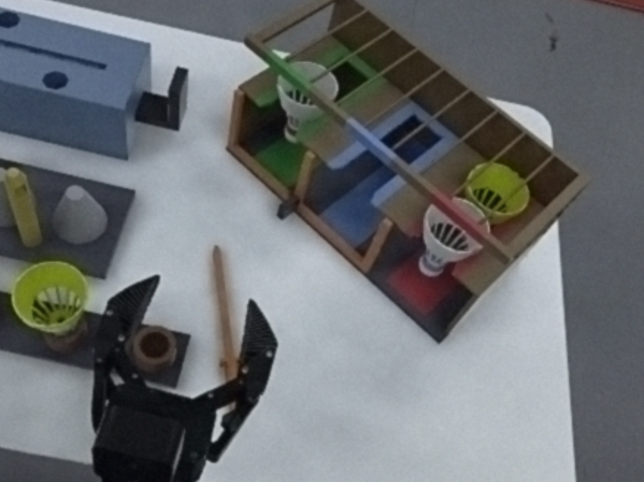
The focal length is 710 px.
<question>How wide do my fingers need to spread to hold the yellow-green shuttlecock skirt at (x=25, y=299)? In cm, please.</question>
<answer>6.8</answer>
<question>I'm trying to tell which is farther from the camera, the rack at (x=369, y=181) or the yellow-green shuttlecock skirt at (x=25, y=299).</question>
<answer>rack</answer>
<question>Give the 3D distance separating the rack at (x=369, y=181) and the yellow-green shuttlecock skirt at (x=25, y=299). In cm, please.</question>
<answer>43.5</answer>
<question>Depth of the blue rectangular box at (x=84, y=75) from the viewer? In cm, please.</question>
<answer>78.3</answer>
